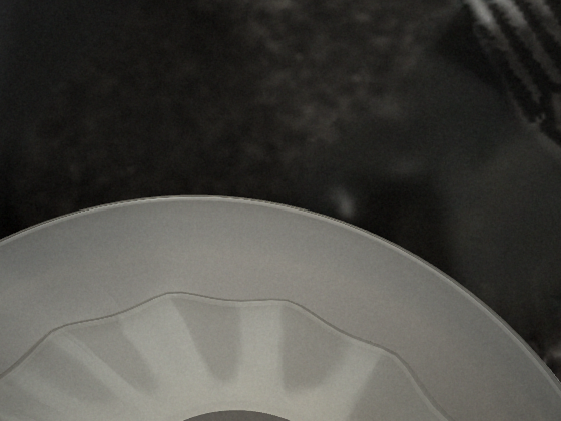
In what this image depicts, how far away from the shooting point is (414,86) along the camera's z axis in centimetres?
22.7

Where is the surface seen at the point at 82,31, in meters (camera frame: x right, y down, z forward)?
(-0.051, -0.046, 0.230)

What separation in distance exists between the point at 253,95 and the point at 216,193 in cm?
2.8

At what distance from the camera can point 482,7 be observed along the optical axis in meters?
0.235

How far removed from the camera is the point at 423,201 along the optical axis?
0.217 m

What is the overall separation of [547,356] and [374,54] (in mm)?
85

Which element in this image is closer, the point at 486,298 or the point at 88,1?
the point at 486,298

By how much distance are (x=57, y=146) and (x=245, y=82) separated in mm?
50

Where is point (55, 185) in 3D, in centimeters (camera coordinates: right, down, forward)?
(-5.5, -0.6, 21.6)

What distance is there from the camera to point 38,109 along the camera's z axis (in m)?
0.222

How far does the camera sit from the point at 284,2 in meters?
0.234

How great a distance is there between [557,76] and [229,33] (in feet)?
0.277

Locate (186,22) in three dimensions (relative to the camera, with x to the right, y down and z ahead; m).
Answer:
(-0.024, -0.049, 0.231)

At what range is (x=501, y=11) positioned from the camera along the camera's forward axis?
0.234 metres

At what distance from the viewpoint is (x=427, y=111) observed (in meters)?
0.224

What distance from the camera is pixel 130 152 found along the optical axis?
0.219 metres

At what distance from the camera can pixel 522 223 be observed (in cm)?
21.6

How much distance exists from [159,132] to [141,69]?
18 mm

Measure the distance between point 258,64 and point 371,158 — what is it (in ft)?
0.124

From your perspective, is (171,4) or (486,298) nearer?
(486,298)
